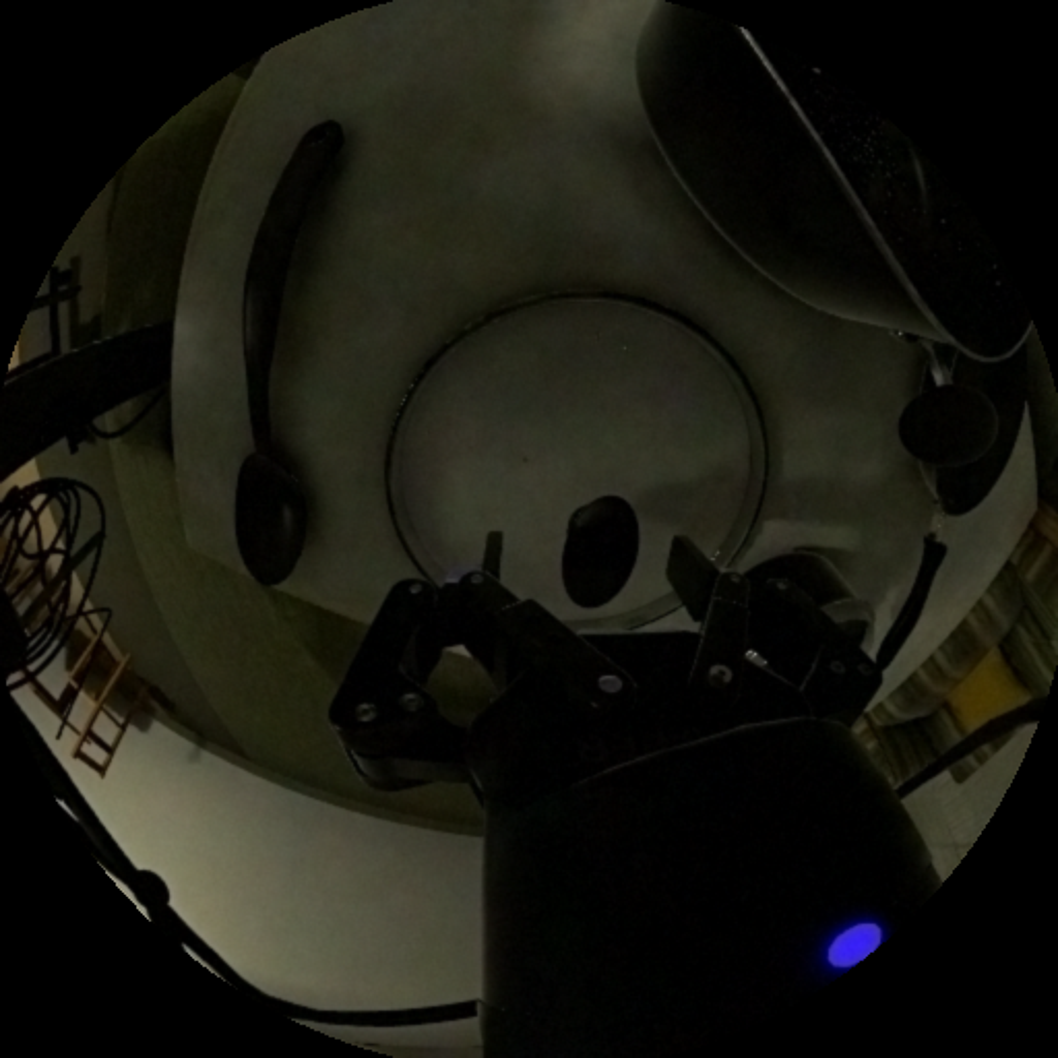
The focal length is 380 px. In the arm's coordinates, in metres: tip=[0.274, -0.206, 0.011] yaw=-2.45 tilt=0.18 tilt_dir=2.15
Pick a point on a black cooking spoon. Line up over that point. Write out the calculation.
Black cooking spoon: pixel (273, 556)
Where the gripper would land: (581, 514)
Error right in the image ≈ -0.207 m
Error up in the image ≈ -0.051 m
Image right, in the arm's axes = (cos(yaw), sin(yaw)) = (cos(-2.45), sin(-2.45)) = (-0.770, -0.638)
Image up, in the arm's axes = (-sin(yaw), cos(yaw)) = (0.638, -0.770)
Move = error right × image right + error up × image up = -0.207 × (-0.770, -0.638) + (-0.051) × (0.638, -0.770) = (0.127, 0.171) m
Goal = tip + move = (0.274, -0.206) + (0.127, 0.171) = (0.401, -0.035) m
Distance to move = √(0.127² + 0.171²) = 0.213 m
Lined up already (within 0.02 m)? 0.213 ≥ 0.02, so no
